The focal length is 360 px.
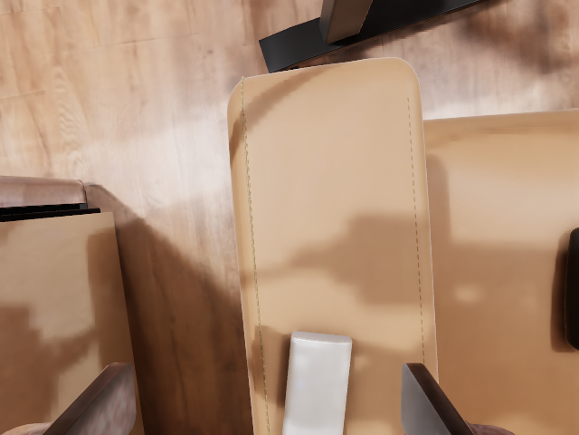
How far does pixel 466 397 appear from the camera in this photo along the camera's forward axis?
439 millimetres

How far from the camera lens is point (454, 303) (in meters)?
0.422

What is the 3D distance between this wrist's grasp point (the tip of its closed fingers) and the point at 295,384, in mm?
66

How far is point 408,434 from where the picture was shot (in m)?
0.108

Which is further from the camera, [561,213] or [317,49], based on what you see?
[317,49]

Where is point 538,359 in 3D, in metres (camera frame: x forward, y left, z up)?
(0.419, -0.293, -0.166)

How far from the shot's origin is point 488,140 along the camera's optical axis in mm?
431

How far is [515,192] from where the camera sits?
16.05 inches

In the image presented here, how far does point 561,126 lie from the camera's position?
437 millimetres

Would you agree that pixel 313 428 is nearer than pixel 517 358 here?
Yes

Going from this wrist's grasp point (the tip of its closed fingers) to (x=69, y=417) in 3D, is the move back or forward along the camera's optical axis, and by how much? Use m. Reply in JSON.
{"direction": "back", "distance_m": 0.042}

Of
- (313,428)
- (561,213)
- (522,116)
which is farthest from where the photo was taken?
(522,116)

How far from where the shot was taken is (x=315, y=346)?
7.15 inches

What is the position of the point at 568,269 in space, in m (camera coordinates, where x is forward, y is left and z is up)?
(0.395, -0.309, -0.058)

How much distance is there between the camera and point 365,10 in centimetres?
66.9

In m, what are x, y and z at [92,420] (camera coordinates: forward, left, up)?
(0.091, 0.050, -0.051)

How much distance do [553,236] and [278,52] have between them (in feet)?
2.059

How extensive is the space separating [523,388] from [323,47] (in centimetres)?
70.0

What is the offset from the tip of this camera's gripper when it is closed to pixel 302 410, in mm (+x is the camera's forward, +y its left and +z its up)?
(57, -15, -44)

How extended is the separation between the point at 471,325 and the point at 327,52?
0.615m

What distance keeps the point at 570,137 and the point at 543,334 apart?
9.25 inches

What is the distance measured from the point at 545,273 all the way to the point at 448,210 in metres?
0.129

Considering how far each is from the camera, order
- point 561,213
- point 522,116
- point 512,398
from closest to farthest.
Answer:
point 561,213 < point 512,398 < point 522,116

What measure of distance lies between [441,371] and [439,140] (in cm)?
28.1

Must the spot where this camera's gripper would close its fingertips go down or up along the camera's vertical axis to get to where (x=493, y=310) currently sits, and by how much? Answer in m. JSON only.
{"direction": "down", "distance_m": 0.053}

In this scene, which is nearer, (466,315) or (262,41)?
(466,315)

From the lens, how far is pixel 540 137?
0.431 meters
